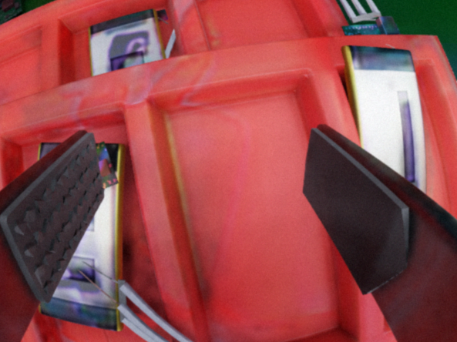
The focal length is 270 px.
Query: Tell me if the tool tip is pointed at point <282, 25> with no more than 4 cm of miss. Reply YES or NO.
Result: NO
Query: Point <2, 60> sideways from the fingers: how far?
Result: 18.1 cm to the left, approximately.
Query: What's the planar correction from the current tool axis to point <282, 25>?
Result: Move the gripper 6.6 cm to the right and 5.7 cm up.
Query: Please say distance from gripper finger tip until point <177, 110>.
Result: Close to 7.6 cm.
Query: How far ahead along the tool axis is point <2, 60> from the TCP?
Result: Around 13.2 cm to go.
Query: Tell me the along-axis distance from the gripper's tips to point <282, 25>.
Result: Around 13.8 cm to go.
